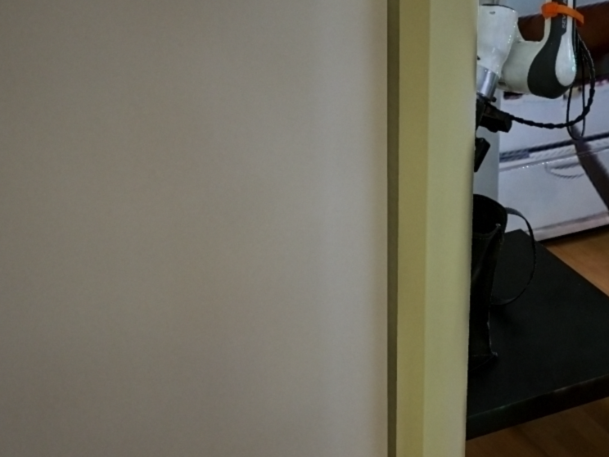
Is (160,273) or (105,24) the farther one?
(160,273)

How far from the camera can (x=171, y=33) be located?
2.313 metres

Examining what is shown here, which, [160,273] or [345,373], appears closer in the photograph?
[160,273]

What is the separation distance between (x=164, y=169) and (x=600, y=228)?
2.281 metres

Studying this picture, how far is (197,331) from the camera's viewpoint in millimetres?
2538

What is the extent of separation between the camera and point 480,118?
9.939ft

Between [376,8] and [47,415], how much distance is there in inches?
29.97

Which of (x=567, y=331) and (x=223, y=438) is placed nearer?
(x=223, y=438)

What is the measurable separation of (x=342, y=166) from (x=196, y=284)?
27.8 centimetres

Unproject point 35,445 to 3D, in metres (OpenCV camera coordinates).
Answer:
(-0.395, 0.319, 2.499)

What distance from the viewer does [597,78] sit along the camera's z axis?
425.4cm

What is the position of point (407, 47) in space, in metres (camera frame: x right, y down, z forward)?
(0.146, -0.257, 2.404)

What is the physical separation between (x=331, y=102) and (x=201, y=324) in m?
0.385

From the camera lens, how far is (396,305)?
8.664ft

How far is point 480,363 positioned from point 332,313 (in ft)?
1.664

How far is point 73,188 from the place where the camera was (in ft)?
7.704

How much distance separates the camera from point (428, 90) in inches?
93.46

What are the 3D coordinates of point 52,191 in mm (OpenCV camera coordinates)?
(-345, -51, 2336)

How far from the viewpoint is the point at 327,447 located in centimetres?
274.3

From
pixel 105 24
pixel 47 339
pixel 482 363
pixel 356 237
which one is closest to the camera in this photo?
pixel 105 24

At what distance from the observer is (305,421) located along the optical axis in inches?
106.31

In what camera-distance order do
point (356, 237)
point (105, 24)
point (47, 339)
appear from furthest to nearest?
point (356, 237), point (47, 339), point (105, 24)

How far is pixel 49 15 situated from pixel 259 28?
306 mm
